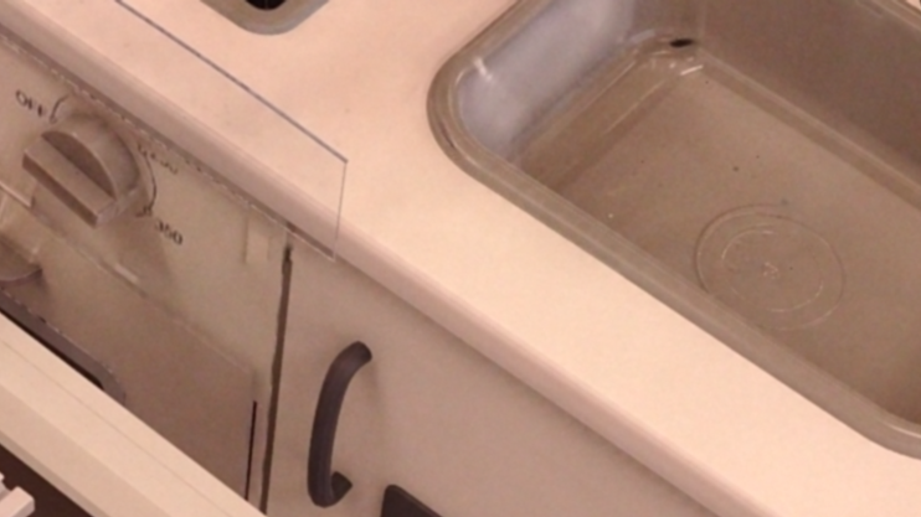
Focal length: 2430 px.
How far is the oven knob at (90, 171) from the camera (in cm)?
86.8
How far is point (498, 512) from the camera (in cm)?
88.6
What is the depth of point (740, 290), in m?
0.906
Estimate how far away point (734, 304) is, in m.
0.901
